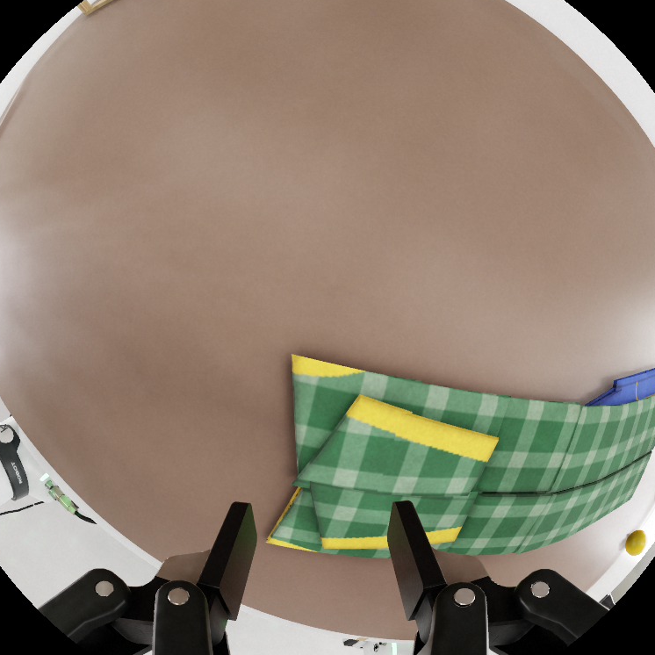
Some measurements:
Input: Tell me the distance from the camera to pixel (496, 527).
Output: About 161 millimetres.
Input: depth of pixel (351, 108)
Output: About 148 millimetres.
Input: is the camera less than 300 millimetres away from pixel (124, 292)
Output: Yes.
Input: Work out which of pixel (392, 608) and pixel (582, 325) is closer to the camera.
Output: Pixel (582, 325).
Input: Report the depth value at pixel (119, 494).
Output: About 178 millimetres.
Input: Give me the range from the camera to pixel (109, 195).
Output: About 153 millimetres.
